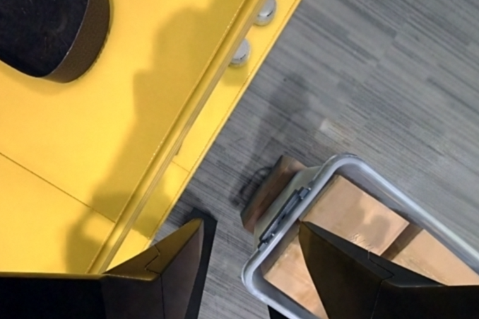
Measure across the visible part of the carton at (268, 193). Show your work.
True size: about 35.4 cm
Edge pixels: (243, 225), (295, 159)
Size in pixels = sqrt((295 - 243)^2 + (225 - 159)^2) = 84 px
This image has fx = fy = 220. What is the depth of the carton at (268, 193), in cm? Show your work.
Depth = focal length * true size / size in pixels = 220 * 35.4 / 84 = 92.7 cm
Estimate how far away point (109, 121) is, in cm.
28.6
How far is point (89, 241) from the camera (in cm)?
31.1
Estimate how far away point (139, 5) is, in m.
0.265
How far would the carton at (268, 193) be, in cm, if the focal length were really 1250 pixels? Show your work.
Depth = focal length * true size / size in pixels = 1250 * 35.4 / 84 = 526.8 cm
